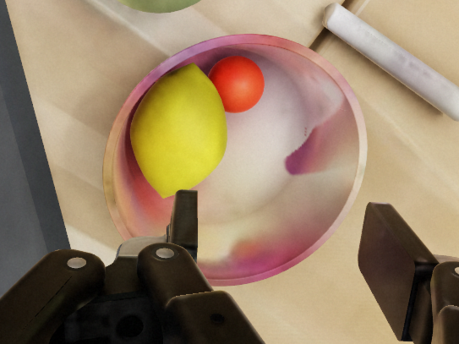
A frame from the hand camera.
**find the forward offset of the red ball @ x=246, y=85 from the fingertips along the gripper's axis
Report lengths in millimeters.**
Approx. 98 mm.

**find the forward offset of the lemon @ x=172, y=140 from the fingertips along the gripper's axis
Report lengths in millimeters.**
Approx. 79 mm.

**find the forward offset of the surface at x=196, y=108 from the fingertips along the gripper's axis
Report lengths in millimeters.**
Approx. 86 mm.

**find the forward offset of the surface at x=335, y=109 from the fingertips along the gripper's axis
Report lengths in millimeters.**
Approx. 101 mm.

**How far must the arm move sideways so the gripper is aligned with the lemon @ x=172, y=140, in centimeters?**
About 3.6 cm left.

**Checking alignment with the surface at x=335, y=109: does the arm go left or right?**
My answer: right.

